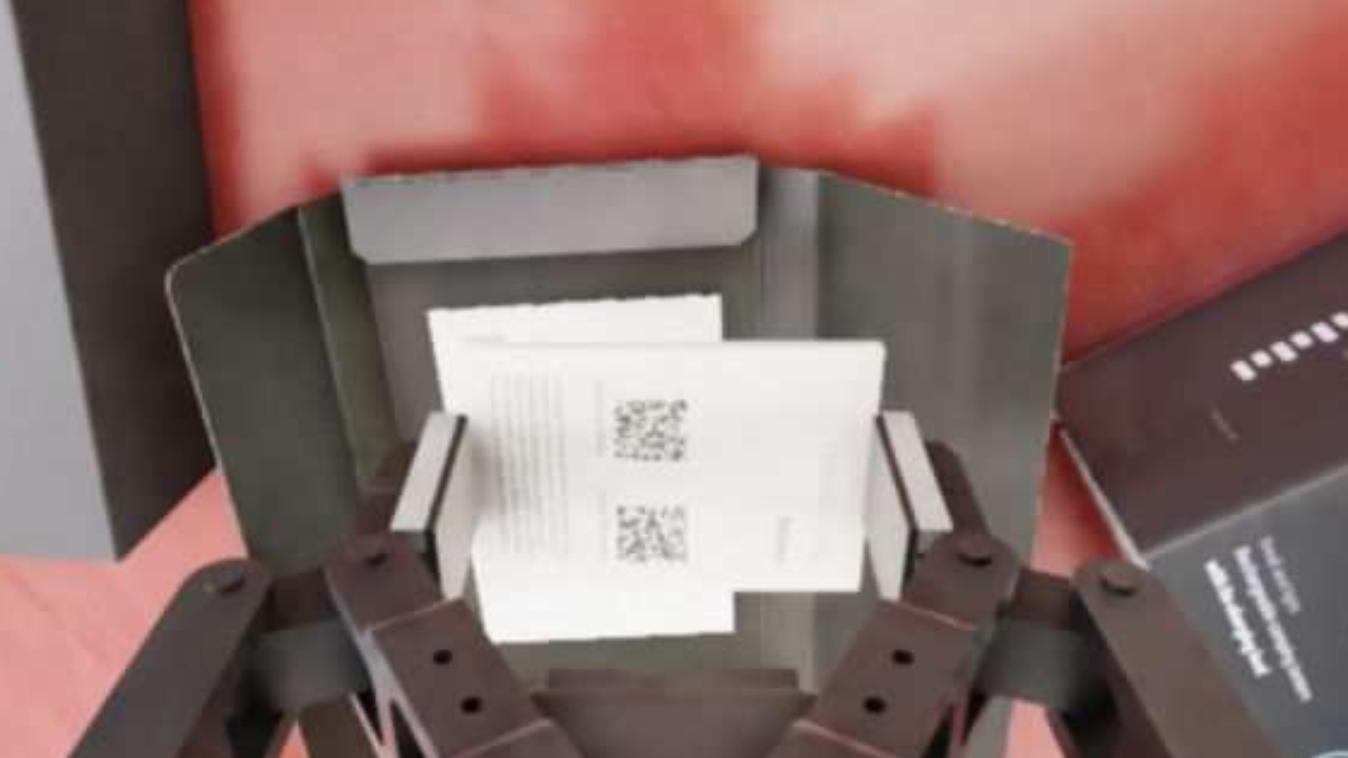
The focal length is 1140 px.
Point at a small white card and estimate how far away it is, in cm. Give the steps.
Pixel: (648, 429)
Edge pixels: (474, 469), (865, 469)
Size in the image = 865 − 474 = 391 px
Physical size ≈ 6.9 cm
Depth = focal length × physical size ÷ size in the image = 1140 × 6.9 ÷ 391 = 20.1 cm
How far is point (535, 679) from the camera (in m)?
0.336
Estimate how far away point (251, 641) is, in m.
0.147
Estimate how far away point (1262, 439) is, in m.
0.229
